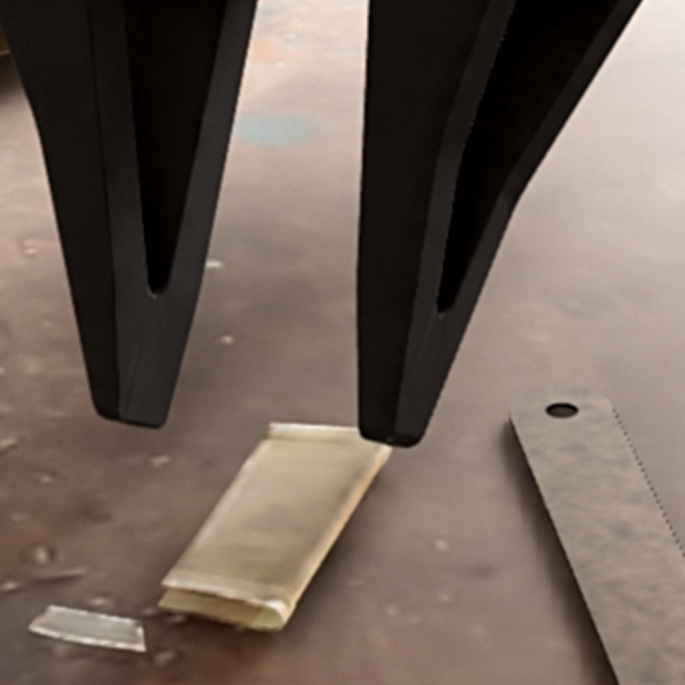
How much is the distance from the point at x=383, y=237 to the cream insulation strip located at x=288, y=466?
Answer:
About 3.3cm
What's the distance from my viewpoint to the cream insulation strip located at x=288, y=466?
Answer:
About 28.9cm
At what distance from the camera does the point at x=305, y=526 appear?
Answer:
About 27.7cm
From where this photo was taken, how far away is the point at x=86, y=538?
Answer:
About 28.4cm
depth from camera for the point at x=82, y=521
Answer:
About 28.8cm
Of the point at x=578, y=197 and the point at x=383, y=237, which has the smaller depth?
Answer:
The point at x=383, y=237
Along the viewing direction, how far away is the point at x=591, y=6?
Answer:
About 30.0cm
